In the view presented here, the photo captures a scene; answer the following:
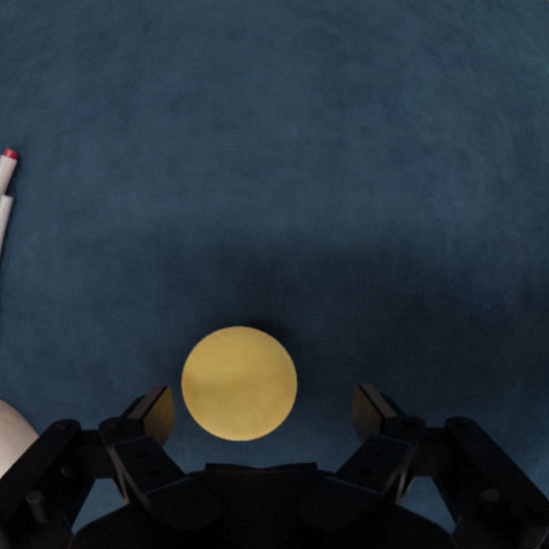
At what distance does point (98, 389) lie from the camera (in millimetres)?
194

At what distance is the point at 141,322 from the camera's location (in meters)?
0.19

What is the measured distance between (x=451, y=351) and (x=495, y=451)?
0.502 ft

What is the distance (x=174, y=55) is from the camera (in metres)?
0.18

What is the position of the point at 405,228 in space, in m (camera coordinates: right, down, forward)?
(0.087, -0.031, 0.198)

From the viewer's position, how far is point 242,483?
67 millimetres

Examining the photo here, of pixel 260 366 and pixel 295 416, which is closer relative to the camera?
pixel 260 366

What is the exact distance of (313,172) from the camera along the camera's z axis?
0.19 m

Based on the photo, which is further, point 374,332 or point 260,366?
point 374,332

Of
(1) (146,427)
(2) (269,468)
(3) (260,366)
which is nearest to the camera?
(2) (269,468)

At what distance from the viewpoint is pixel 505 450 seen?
217mm

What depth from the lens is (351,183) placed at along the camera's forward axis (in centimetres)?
19.5

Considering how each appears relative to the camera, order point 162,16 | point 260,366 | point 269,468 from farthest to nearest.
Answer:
point 162,16 → point 260,366 → point 269,468

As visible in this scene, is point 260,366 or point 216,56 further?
point 216,56

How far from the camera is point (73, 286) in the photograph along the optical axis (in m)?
0.19

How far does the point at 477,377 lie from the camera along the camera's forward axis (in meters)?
0.21

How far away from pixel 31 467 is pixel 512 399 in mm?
324

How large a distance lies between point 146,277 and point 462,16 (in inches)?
13.78

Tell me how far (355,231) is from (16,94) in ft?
0.97

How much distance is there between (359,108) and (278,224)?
99 mm

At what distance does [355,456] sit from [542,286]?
256 mm

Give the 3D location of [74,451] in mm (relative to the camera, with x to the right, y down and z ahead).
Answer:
(-67, 57, 79)

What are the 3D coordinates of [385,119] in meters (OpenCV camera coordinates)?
(0.076, -0.108, 0.193)
